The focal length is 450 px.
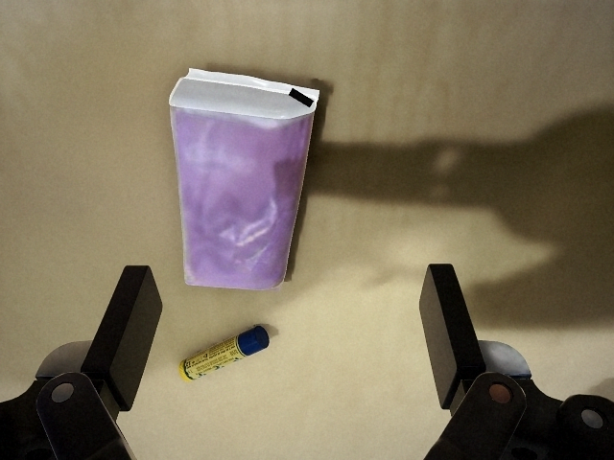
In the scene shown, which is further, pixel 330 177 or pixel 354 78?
pixel 330 177

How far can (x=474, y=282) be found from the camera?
27.1cm

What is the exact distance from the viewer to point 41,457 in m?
0.106

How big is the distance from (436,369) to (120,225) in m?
0.182

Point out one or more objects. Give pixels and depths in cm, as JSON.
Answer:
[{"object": "purple packet", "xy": [241, 218], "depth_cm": 21.3}]

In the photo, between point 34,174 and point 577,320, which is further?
point 577,320

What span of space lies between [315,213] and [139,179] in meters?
0.090

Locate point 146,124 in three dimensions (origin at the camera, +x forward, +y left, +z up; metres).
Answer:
(0.202, 0.073, 0.048)

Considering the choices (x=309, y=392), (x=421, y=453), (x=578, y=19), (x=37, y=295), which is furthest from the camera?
(x=421, y=453)

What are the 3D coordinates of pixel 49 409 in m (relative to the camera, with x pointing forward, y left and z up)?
(0.098, 0.057, -0.040)

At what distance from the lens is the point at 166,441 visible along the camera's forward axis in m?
0.402

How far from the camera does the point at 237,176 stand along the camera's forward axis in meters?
0.196

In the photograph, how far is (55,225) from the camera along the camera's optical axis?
0.786ft

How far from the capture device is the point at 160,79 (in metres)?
0.189

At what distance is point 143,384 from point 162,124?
0.225 metres

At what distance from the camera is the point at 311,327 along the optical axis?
298 millimetres

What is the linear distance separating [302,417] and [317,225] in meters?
0.209

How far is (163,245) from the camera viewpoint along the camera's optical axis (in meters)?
0.250
